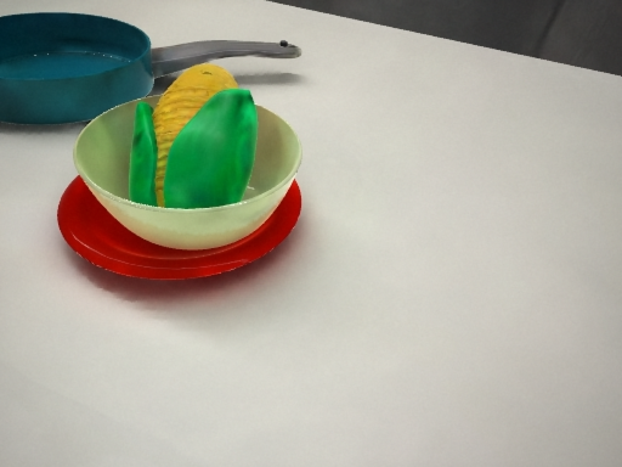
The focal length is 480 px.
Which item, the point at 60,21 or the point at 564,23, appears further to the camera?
the point at 564,23

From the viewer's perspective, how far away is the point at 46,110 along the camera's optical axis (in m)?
0.26

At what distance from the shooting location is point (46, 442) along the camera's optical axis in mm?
133

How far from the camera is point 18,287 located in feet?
0.57

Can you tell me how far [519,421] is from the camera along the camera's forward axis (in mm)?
149

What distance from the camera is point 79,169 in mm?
161

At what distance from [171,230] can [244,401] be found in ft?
0.19

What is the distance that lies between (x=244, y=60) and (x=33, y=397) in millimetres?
289

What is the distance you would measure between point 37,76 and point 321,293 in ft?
0.82

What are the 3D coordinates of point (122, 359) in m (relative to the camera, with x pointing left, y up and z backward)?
(0.060, -0.040, -0.155)

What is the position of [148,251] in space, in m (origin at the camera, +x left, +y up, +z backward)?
(0.063, -0.007, -0.190)

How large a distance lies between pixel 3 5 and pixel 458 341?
1.541ft

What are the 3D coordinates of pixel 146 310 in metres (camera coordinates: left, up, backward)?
(0.058, -0.027, -0.171)

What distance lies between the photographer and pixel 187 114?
0.17 meters

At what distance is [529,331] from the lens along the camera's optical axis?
0.584 ft

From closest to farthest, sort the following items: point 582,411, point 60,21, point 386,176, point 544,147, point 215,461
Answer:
point 215,461 → point 582,411 → point 386,176 → point 544,147 → point 60,21

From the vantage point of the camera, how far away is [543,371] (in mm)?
165

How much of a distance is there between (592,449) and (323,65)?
0.31 metres

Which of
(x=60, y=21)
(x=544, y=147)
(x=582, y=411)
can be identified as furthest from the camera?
(x=60, y=21)

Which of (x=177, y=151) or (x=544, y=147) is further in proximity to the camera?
(x=544, y=147)

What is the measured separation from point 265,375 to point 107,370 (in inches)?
1.94

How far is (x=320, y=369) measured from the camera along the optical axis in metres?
0.16

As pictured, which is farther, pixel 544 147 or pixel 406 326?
pixel 544 147
